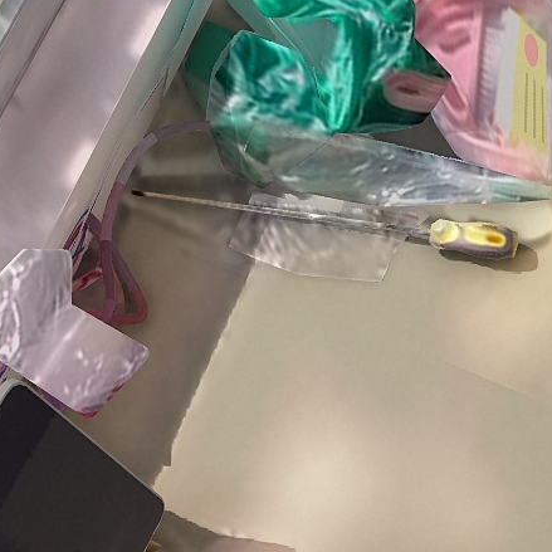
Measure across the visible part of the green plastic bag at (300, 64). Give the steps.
Actual size ~ 17.5 cm
Opposite edges: (205, 110), (416, 10)
Size in the image = sqrt((416 - 205)**2 + (110 - 10)**2) = 233 px
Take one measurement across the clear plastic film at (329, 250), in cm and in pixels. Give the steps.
Actual size ~ 12.7 cm
Opposite edges: (231, 237), (392, 259)
Size in the image = sqrt((392 - 231)**2 + (259 - 237)**2) = 162 px
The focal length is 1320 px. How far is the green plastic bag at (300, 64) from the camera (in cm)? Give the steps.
Distance = focal length * actual size / size in the image = 1320 * 17.5 / 233 = 99.1 cm
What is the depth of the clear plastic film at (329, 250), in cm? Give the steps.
Distance = focal length * actual size / size in the image = 1320 * 12.7 / 162 = 103.5 cm
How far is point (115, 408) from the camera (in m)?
0.984
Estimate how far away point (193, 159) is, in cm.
105.6
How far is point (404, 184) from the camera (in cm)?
101.4
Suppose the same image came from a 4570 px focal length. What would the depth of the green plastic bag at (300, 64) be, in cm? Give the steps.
Distance = focal length * actual size / size in the image = 4570 * 17.5 / 233 = 343.2 cm
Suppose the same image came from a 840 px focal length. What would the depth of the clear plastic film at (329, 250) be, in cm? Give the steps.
Distance = focal length * actual size / size in the image = 840 * 12.7 / 162 = 65.9 cm
